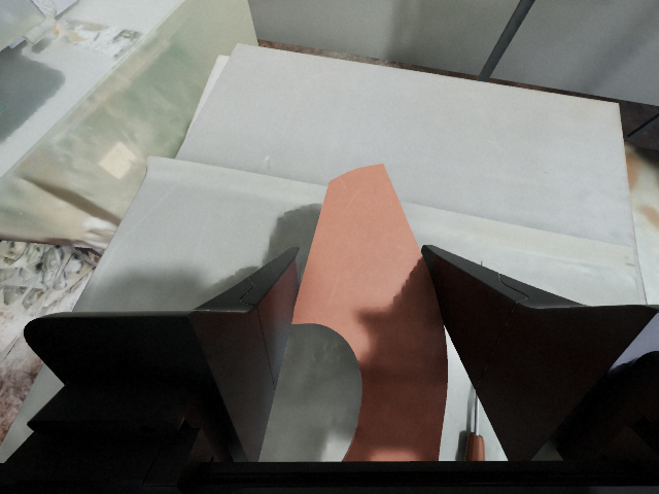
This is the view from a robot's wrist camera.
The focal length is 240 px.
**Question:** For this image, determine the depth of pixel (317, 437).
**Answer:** 12.9 cm

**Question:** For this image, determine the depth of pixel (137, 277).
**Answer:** 15.9 cm

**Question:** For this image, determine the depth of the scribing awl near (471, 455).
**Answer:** 12.0 cm

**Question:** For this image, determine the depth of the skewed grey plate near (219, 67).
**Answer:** 23.2 cm

